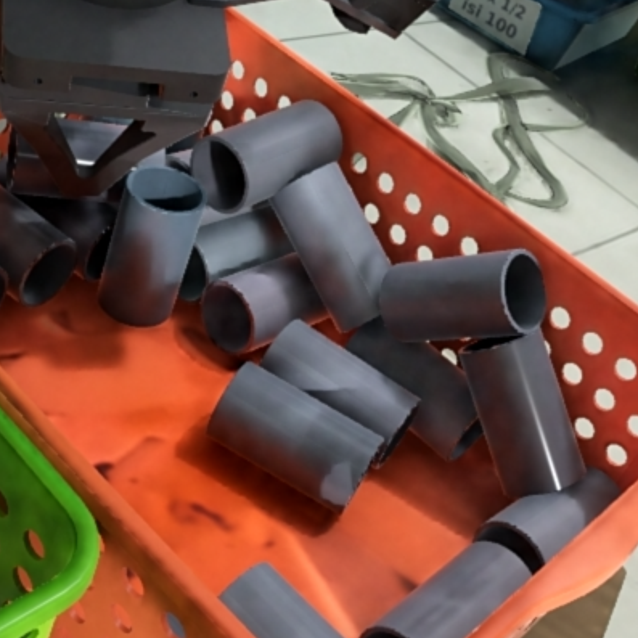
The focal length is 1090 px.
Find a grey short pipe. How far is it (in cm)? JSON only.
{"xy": [470, 298], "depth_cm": 38.4}
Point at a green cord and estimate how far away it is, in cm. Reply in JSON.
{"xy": [492, 63], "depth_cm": 132.2}
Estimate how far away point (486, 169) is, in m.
1.114
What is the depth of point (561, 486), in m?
0.382
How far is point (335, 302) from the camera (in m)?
0.421
